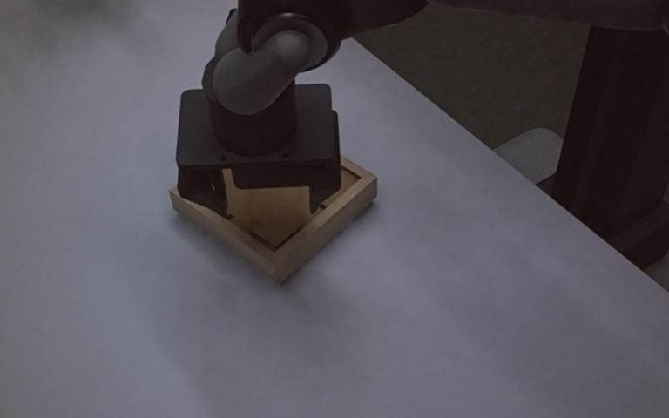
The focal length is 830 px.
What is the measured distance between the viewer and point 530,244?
65.5 cm

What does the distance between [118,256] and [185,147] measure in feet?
0.541

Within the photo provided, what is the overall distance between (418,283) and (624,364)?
0.516ft

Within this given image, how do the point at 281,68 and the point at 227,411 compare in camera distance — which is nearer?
the point at 281,68

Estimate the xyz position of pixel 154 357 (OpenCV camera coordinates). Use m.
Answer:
(-0.130, 0.107, 0.597)

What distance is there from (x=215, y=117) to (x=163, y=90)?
11.97 inches

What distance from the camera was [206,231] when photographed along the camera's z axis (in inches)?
26.08

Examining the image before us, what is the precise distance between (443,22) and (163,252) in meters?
1.326

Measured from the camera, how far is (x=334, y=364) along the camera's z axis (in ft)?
1.929

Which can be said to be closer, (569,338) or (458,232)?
(569,338)

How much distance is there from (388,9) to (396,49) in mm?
1388

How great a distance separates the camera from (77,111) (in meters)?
0.779

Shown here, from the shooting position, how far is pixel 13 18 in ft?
2.897

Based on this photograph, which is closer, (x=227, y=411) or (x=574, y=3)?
(x=574, y=3)

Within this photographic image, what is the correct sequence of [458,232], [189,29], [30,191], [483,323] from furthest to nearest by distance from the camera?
[189,29], [30,191], [458,232], [483,323]

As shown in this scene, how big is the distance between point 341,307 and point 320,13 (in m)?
0.255

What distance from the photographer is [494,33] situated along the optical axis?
1815mm

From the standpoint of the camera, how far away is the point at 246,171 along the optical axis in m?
0.535

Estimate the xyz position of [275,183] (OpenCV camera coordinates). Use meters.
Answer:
(-0.039, -0.017, 0.547)

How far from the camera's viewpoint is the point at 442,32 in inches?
71.78

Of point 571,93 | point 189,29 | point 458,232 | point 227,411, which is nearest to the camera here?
point 227,411

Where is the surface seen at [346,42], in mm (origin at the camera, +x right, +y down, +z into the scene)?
(12, -168, 837)

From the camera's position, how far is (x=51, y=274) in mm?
650
